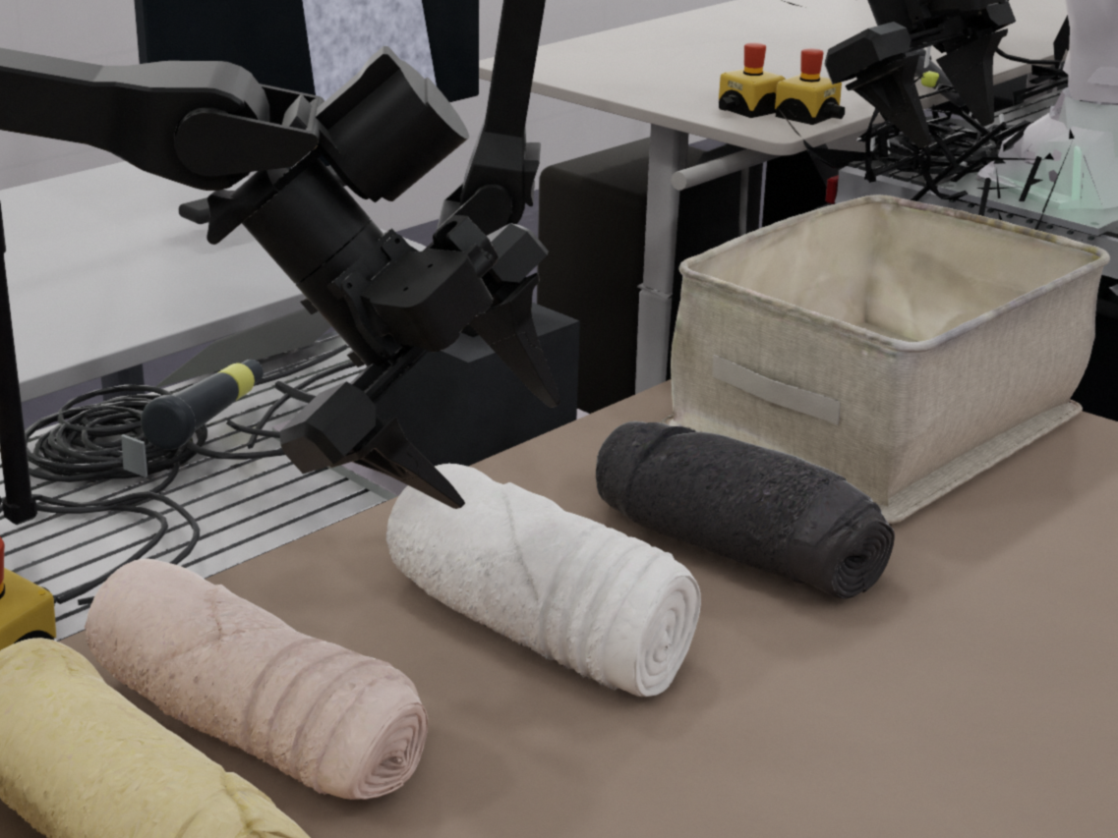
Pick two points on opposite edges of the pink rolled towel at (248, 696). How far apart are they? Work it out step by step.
Actual size ≈ 7.3 cm
Opposite edges: (227, 742), (283, 621)
Apparent size = √((283 - 227)² + (742 - 621)²) = 133 px
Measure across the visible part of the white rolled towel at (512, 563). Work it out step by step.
Actual size ≈ 21.1 cm
Opposite edges: (392, 510), (690, 643)
Apparent size = √((690 - 392)² + (643 - 510)²) = 326 px
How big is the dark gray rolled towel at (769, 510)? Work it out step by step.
Actual size ≈ 21.2 cm
Opposite edges: (599, 450), (890, 553)
Apparent size = √((890 - 599)² + (553 - 450)²) = 309 px
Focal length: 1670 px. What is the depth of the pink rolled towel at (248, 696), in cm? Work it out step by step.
Distance = focal length × actual size / apparent size = 1670 × 7.3 / 133 = 91.7 cm
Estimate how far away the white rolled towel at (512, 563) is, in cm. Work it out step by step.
Distance = focal length × actual size / apparent size = 1670 × 21.1 / 326 = 108.1 cm
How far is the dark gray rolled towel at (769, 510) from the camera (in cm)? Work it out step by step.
Distance = focal length × actual size / apparent size = 1670 × 21.2 / 309 = 114.6 cm
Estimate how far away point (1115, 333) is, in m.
2.332
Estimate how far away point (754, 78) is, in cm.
257.0
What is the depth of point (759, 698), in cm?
100.6
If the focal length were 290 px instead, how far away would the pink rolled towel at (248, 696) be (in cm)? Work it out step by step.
Distance = focal length × actual size / apparent size = 290 × 7.3 / 133 = 15.9 cm
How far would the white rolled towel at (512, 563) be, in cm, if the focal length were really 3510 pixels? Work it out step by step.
Distance = focal length × actual size / apparent size = 3510 × 21.1 / 326 = 227.2 cm
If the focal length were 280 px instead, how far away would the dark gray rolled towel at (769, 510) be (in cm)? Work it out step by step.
Distance = focal length × actual size / apparent size = 280 × 21.2 / 309 = 19.2 cm
